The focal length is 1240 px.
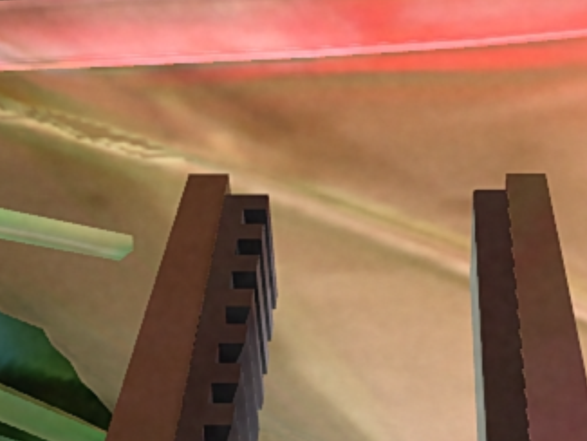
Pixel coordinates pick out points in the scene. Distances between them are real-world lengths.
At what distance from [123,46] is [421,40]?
3.8 centimetres

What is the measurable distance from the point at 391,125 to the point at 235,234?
0.225 ft

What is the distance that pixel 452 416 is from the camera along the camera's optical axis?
0.794 feet

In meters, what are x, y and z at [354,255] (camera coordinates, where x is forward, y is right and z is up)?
(0.199, 0.010, -0.006)

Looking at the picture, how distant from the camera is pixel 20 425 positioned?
0.21 m

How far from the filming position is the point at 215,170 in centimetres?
18.3

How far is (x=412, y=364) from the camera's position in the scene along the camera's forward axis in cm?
22.6

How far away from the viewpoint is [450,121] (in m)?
0.17

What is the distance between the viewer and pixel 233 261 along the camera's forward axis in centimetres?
10.4

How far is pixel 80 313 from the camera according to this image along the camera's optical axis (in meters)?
0.22

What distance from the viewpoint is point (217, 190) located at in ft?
0.36

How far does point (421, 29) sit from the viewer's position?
151mm

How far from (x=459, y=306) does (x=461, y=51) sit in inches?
2.48

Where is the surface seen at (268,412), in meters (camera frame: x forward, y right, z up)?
(0.246, -0.005, -0.037)

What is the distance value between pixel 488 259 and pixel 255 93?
72 mm

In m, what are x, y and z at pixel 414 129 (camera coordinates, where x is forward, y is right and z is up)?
(0.172, 0.017, 0.013)
